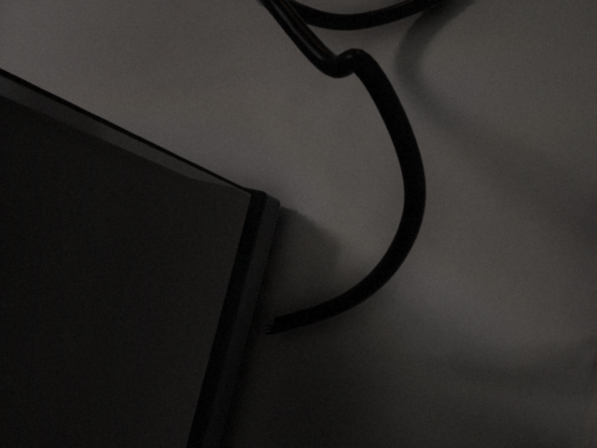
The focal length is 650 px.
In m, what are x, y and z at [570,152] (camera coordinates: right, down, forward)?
(0.112, -0.029, 0.267)

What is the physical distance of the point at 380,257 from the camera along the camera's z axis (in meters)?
0.284

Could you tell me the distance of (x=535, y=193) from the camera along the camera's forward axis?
0.880 feet

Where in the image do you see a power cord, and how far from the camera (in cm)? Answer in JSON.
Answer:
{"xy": [412, 219], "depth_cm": 21.1}

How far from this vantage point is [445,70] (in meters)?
0.286

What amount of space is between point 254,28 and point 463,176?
0.413 feet

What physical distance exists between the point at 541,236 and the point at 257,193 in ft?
0.392

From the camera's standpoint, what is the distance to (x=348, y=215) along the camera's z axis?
0.952 ft

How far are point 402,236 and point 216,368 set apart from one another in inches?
4.12

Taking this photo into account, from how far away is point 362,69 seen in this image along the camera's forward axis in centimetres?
19.0

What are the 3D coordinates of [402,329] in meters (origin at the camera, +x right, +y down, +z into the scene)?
(0.045, 0.045, 0.277)

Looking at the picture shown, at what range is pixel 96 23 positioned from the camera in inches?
13.58

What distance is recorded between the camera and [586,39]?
0.888 feet

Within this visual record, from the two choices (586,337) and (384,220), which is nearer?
(586,337)

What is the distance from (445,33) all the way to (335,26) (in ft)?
0.168

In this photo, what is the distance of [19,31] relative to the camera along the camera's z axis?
0.359 meters

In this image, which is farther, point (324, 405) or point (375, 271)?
point (324, 405)

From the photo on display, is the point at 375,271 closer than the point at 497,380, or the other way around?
the point at 375,271
